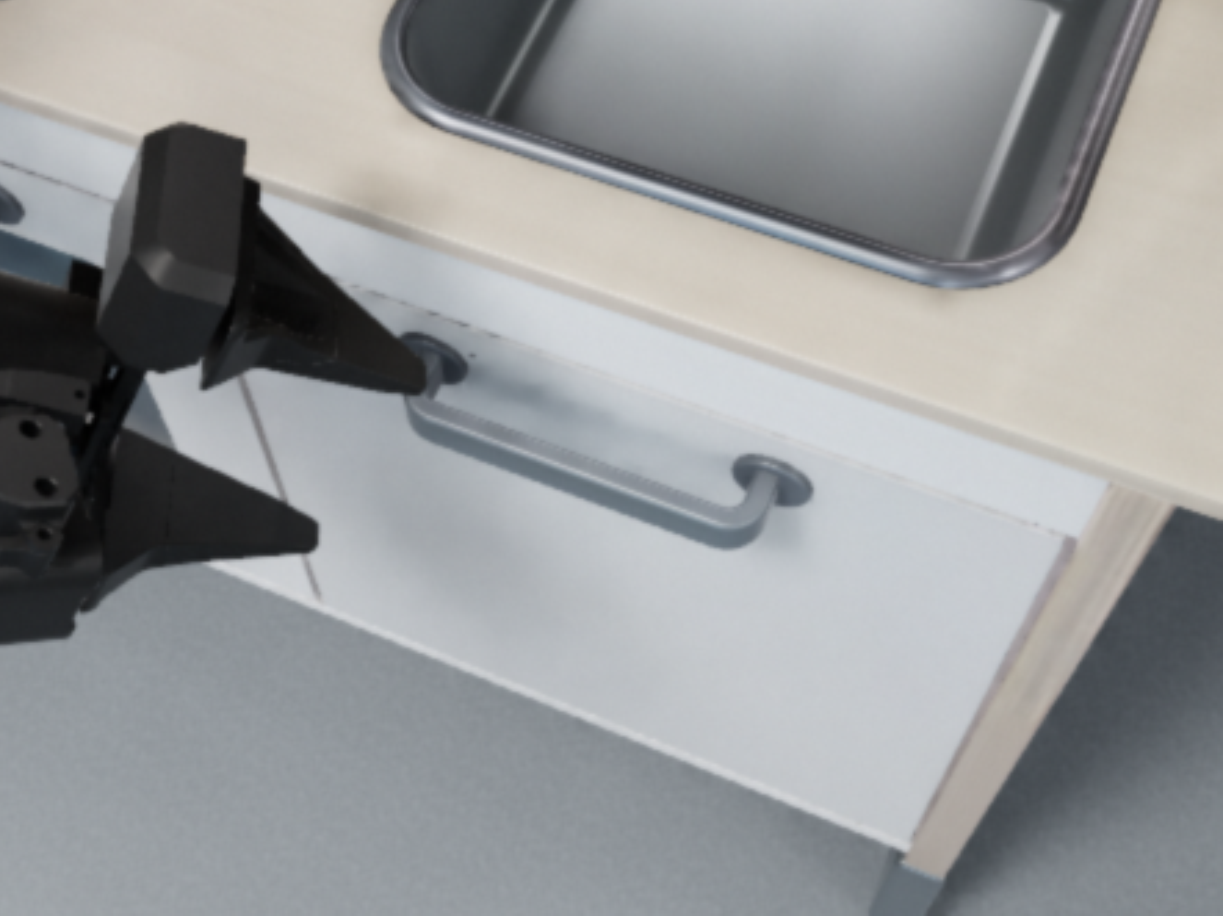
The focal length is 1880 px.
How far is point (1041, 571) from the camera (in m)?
0.613
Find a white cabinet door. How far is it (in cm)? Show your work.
Position in the image: (706, 648)
Endpoints: (249, 389), (987, 689)
Apparent size = sqrt((987 - 249)^2 + (689 - 389)^2) = 797 px
Real size ≈ 31.4 cm
Depth = focal length * real size / apparent size = 1880 * 31.4 / 797 = 74.1 cm
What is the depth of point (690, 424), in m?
0.636
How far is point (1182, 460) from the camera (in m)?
0.527
